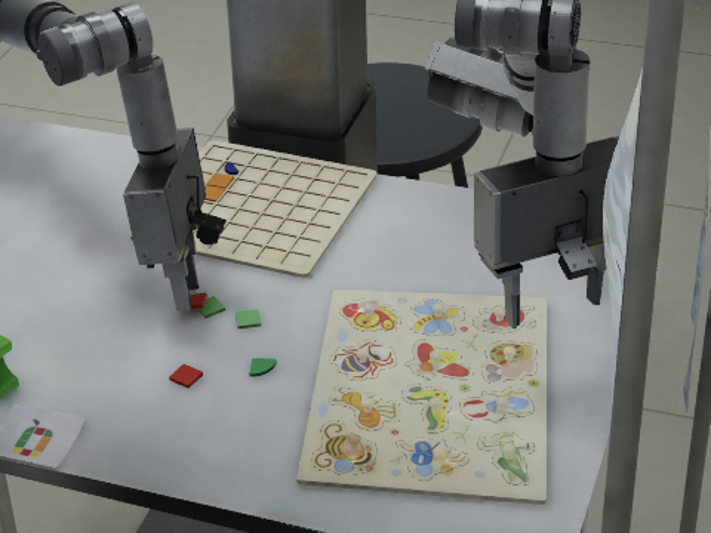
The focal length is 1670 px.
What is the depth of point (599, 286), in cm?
162.7
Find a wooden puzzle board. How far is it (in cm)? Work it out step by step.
Position in the image: (467, 481)
Endpoints: (314, 387), (546, 401)
Span in pixels = sqrt((546 - 314)^2 + (401 - 387)^2) = 232 px
Physical span ≈ 23.1 cm
Distance from the camera = focal length * physical span / span in pixels = 1670 * 23.1 / 232 = 166.3 cm
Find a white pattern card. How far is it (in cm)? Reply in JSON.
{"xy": [59, 431], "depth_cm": 166.9}
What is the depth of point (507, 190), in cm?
151.0
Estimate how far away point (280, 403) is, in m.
1.68
